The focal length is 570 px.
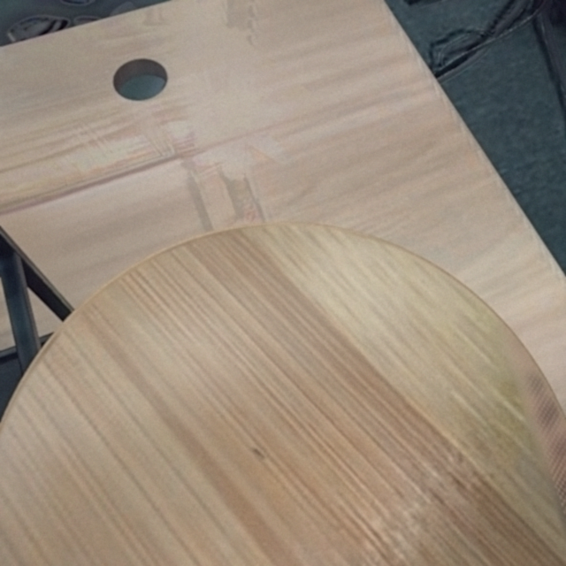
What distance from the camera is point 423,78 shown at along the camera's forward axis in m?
0.520

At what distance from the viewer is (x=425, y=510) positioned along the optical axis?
0.204ft

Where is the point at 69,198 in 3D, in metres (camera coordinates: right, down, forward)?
(-0.175, -0.069, 0.464)

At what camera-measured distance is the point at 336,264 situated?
0.074 m

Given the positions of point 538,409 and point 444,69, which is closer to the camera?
point 538,409

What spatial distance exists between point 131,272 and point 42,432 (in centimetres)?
2.2

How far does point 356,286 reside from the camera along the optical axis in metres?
0.073

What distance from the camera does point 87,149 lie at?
48.4 centimetres

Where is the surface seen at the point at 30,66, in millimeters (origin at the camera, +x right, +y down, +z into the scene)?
(-232, -198, 519)

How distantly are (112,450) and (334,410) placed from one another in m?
0.026

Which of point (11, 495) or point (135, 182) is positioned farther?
point (135, 182)

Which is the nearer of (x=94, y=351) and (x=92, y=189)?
(x=94, y=351)

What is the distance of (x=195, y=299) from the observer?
0.072 meters

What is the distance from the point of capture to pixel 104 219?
45.7 centimetres

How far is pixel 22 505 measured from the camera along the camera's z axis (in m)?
0.062

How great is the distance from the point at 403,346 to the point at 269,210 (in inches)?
15.69

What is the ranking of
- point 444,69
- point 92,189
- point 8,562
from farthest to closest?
point 444,69 → point 92,189 → point 8,562

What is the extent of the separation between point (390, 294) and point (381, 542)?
29mm

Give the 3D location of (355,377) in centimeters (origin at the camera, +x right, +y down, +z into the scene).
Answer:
(0.9, 1.1, 6.8)

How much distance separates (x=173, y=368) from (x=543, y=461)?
4.4 cm

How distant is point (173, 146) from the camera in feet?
1.595

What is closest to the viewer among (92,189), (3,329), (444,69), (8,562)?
(8,562)

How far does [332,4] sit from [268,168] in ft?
0.662
